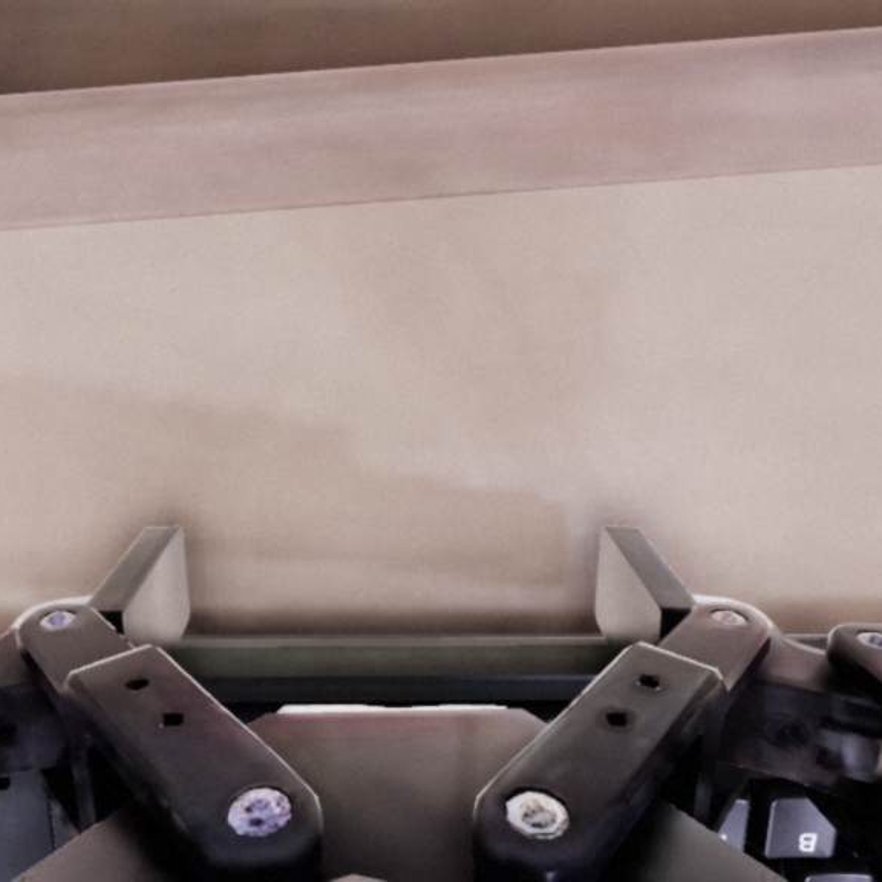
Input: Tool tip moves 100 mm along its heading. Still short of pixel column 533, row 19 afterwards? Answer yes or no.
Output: no
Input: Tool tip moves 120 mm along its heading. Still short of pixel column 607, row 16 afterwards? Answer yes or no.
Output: no
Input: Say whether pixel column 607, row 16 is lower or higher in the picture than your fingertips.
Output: higher
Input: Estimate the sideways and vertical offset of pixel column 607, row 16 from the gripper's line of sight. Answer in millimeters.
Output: right by 57; up by 122
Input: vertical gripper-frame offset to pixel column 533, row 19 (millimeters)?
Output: up by 121
